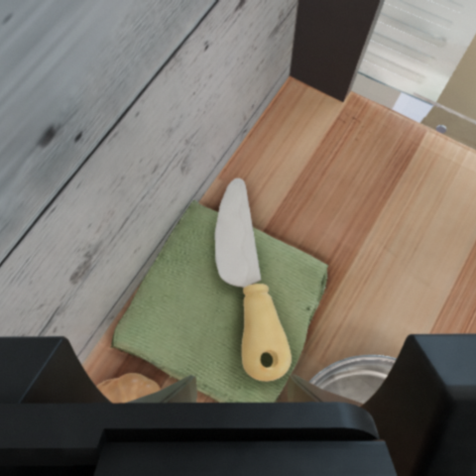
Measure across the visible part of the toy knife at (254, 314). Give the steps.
Actual size ≈ 11.7 cm
Edge pixels: (223, 195), (272, 380)
Size in pixels = √((272 - 223)² + (380 - 195)²) = 191 px
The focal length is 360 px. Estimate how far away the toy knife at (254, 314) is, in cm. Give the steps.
Distance from the camera = focal length × actual size / size in pixels = 360 × 11.7 / 191 = 22.1 cm
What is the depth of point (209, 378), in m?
0.21
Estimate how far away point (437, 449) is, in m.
0.05
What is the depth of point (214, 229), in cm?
23.7
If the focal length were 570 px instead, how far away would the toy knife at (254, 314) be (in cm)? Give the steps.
Distance from the camera = focal length × actual size / size in pixels = 570 × 11.7 / 191 = 34.9 cm
